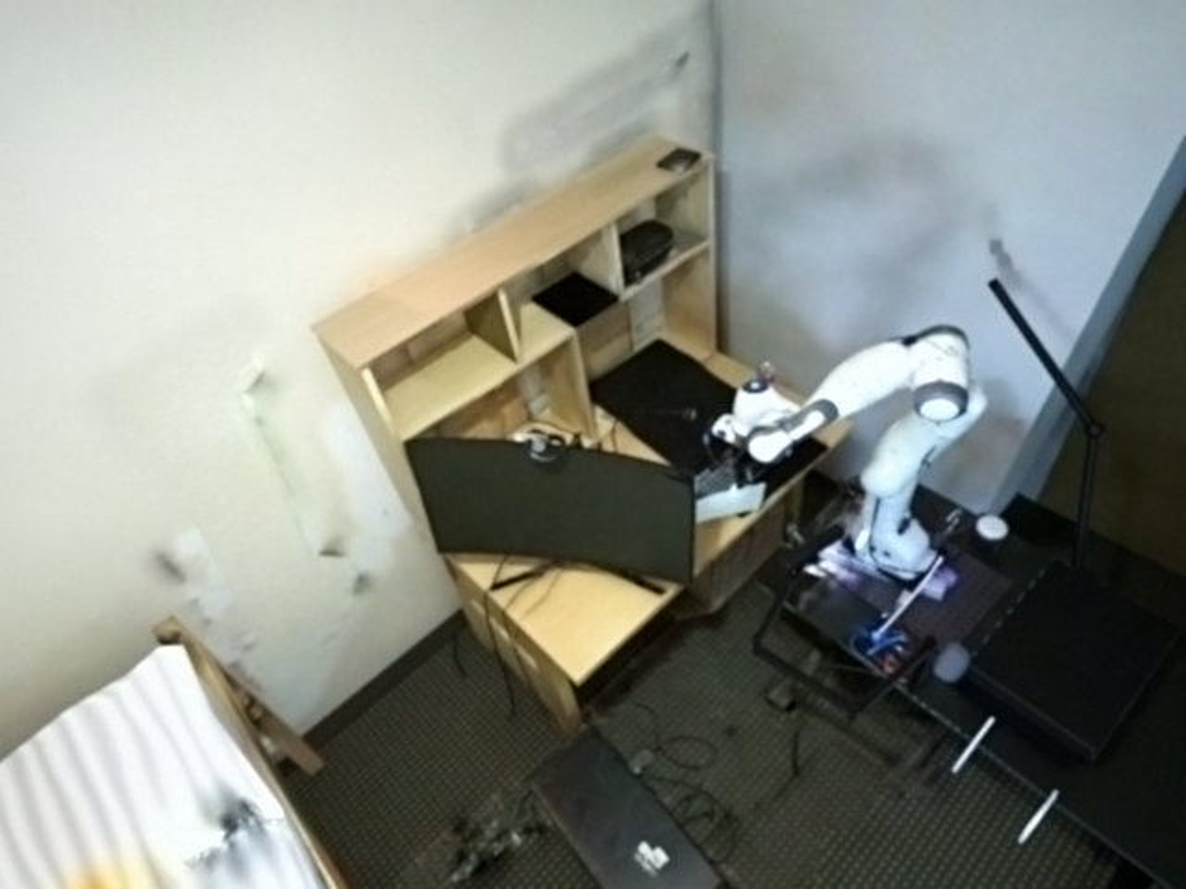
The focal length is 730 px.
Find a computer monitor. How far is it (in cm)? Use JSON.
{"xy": [569, 512], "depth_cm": 186.9}
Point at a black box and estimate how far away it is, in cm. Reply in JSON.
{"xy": [1040, 739], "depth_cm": 163.4}
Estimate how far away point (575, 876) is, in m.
2.28
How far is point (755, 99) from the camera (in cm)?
236.2
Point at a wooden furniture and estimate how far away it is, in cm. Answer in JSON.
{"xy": [753, 545], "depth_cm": 280.1}
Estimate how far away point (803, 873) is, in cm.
220.7
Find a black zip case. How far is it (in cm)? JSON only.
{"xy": [638, 241], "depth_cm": 219.0}
